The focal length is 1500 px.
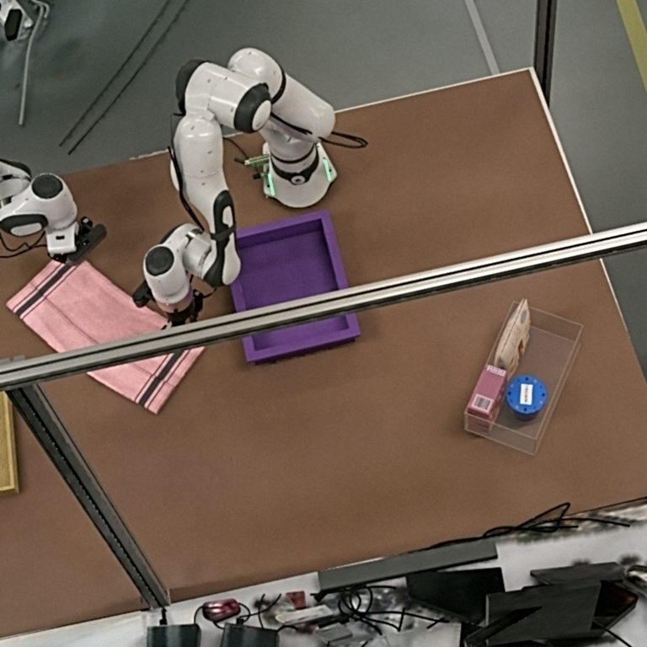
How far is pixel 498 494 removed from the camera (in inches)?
134.33

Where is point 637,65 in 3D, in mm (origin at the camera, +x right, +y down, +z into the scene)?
(995, -819, 4762)

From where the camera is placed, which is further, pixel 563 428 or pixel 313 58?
pixel 313 58

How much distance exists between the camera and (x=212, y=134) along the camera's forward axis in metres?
3.155

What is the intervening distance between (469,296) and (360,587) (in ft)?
2.537

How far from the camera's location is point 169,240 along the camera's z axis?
336.9 cm

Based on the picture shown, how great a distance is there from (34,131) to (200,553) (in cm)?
195.5

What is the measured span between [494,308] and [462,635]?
2.649 ft

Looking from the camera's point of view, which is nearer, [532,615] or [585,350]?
[532,615]

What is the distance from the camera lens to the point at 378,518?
134.34 inches

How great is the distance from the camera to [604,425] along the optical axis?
346.3 cm

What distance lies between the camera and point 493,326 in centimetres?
360.1

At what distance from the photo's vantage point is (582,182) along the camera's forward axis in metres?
4.589

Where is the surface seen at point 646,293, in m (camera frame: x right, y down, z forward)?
(0.947, -0.088, 4.401)

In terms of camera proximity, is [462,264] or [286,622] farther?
[286,622]

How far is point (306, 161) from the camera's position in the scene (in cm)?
363.1

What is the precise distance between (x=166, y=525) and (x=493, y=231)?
1077 millimetres
